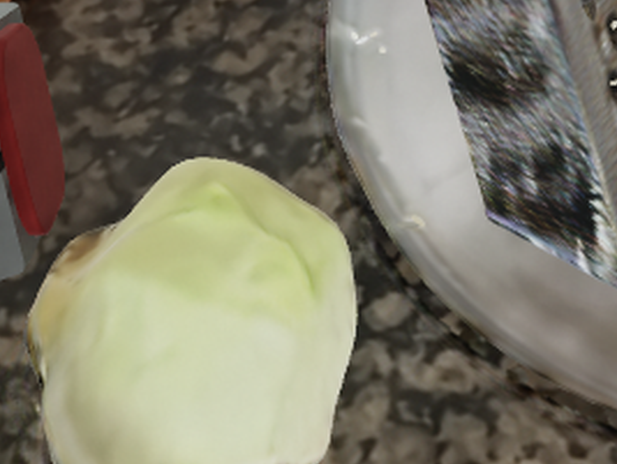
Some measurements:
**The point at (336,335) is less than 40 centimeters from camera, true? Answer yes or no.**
Yes

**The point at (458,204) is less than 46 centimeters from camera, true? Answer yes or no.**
Yes

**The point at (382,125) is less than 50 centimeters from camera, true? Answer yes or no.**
Yes

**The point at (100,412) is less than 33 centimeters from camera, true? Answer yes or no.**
Yes

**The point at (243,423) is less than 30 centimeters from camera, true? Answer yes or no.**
Yes

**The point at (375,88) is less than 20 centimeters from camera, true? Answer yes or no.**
No

